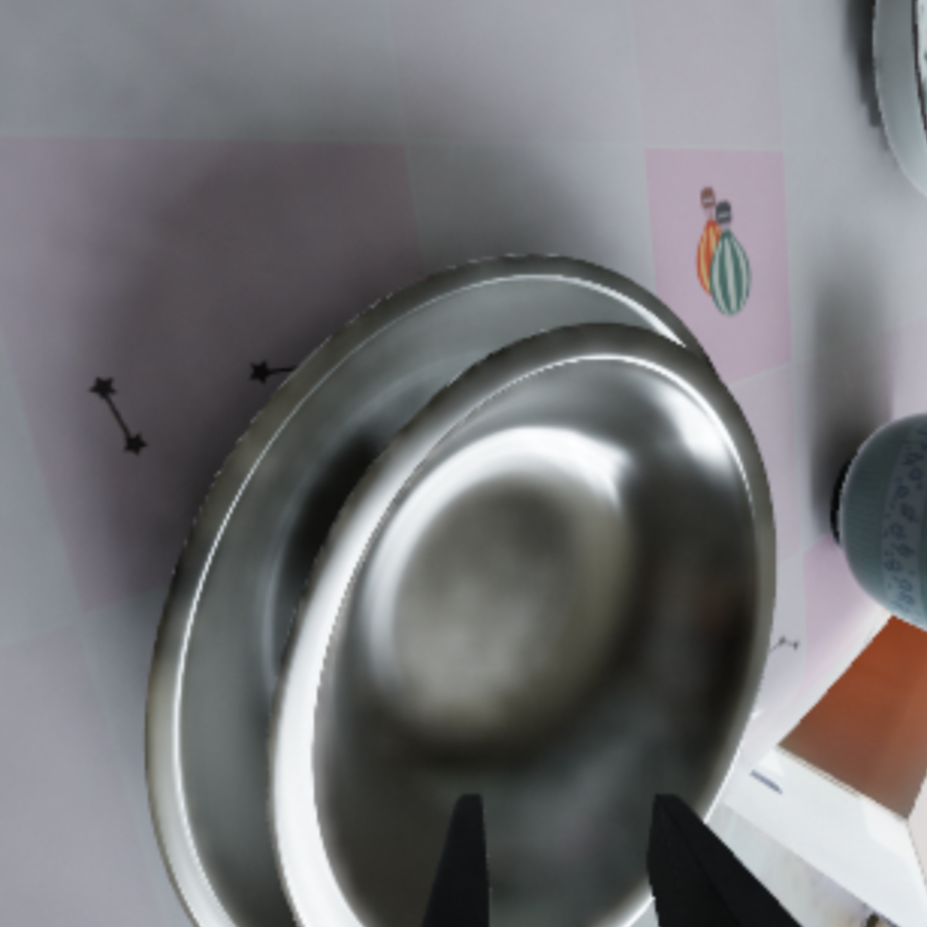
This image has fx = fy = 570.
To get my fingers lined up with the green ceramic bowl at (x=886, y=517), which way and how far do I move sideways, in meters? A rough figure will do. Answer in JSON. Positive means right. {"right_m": 0.18}
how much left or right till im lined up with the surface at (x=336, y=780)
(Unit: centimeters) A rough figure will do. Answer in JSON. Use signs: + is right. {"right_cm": -4}
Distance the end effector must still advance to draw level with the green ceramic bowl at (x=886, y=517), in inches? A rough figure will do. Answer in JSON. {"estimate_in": 7}
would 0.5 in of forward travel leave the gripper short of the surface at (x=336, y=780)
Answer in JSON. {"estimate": true}
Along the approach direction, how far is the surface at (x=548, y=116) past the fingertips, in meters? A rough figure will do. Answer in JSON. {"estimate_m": 0.14}
